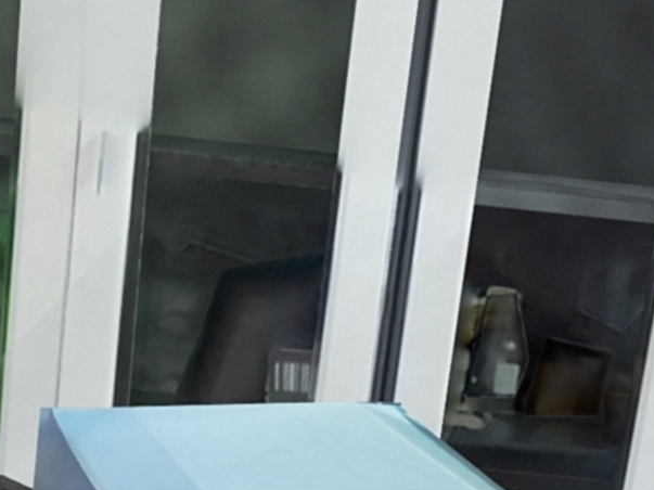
| the spot at (174,441) z-depth | 44.7 centimetres |
| the spot at (269,476) distance to camera | 42.4 centimetres |
| the spot at (353,460) depth estimate | 45.2 centimetres |
| the spot at (76,423) depth value | 46.0 centimetres |
